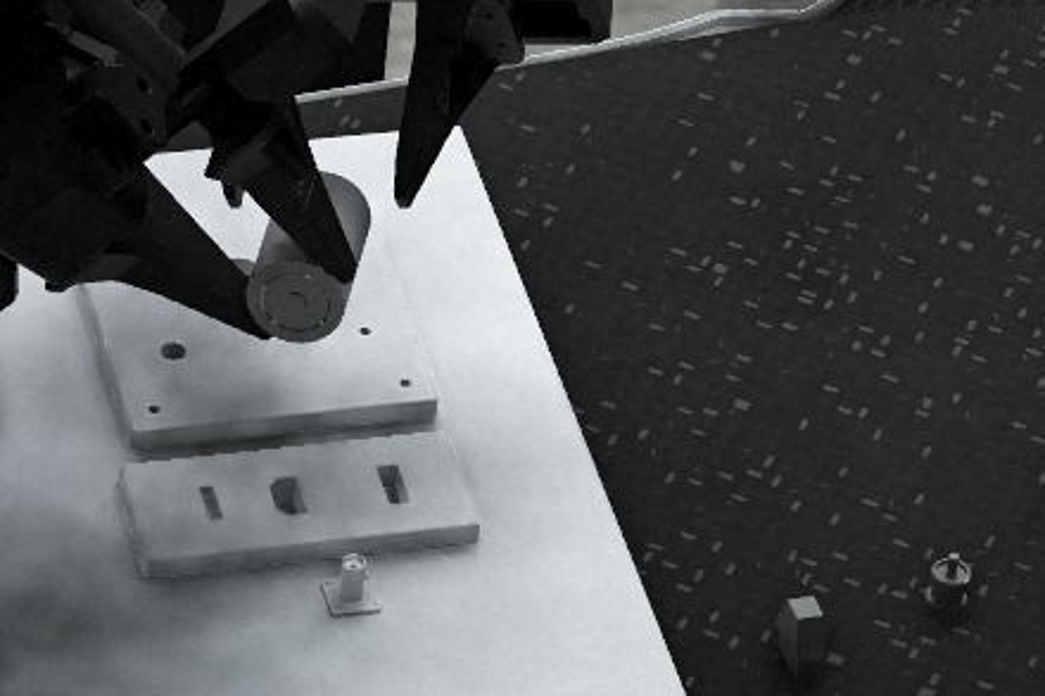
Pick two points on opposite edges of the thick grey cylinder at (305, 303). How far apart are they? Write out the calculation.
Actual span ≈ 3.5 cm
Edges: (254, 264), (336, 327)
Span in the image = √((336 - 254)² + (327 - 264)²) = 103 px
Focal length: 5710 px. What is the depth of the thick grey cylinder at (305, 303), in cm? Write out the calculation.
Depth = focal length × actual span / span in the image = 5710 × 3.5 / 103 = 194.0 cm
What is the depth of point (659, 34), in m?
2.200
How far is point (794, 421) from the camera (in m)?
2.040
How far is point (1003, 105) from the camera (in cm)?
219.1
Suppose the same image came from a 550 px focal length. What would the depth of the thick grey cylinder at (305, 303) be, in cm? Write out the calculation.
Depth = focal length × actual span / span in the image = 550 × 3.5 / 103 = 18.7 cm
